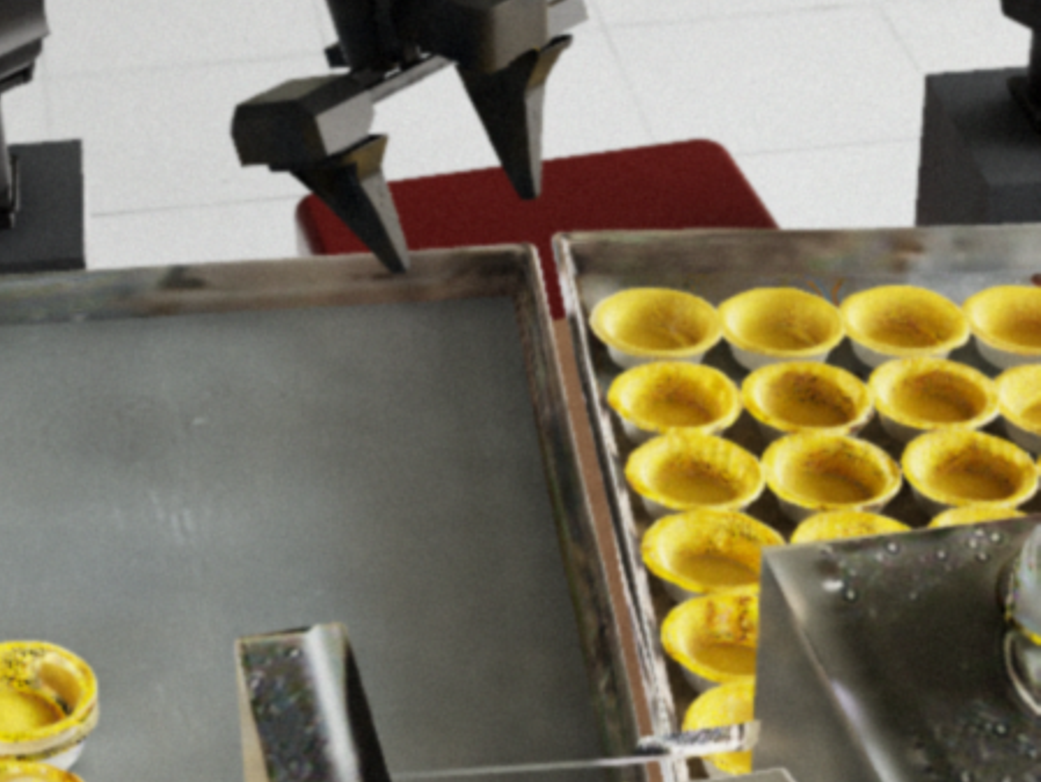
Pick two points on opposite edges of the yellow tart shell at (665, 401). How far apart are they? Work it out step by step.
True span ≈ 6.3 cm
Opposite edges: (614, 408), (741, 393)
Span in pixels = √((741 − 614)² + (408 − 393)²) = 128 px
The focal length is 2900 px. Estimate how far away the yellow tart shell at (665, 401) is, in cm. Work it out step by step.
Distance from the camera = focal length × true span ÷ span in pixels = 2900 × 6.3 ÷ 128 = 142.7 cm
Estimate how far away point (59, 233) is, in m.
1.64
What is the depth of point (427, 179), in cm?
183.1
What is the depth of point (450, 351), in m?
1.48
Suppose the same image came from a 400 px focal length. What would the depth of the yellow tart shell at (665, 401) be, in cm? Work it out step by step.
Distance from the camera = focal length × true span ÷ span in pixels = 400 × 6.3 ÷ 128 = 19.7 cm
